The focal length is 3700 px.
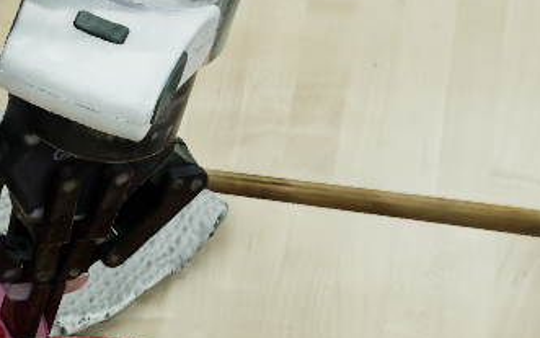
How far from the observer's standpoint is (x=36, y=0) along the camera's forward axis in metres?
1.450

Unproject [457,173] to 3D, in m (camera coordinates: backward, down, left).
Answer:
(-1.873, 0.002, -0.095)

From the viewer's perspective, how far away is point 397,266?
1.823 m

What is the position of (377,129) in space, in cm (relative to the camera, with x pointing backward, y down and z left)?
(-189.3, -2.0, -5.5)

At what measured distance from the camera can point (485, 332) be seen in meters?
1.796

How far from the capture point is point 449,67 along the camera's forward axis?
1930 mm

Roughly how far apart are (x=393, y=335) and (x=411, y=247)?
0.201 ft

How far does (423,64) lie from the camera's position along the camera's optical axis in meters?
1.930

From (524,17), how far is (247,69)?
0.512 feet

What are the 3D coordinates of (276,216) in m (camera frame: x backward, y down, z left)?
(-1.843, 0.024, -0.003)

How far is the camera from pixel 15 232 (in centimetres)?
158.6

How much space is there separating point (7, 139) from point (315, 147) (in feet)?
1.230

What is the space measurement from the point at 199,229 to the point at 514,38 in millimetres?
237

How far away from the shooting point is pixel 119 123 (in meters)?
1.434

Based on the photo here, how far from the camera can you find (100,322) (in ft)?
5.824

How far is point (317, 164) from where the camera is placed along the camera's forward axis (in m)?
1.871
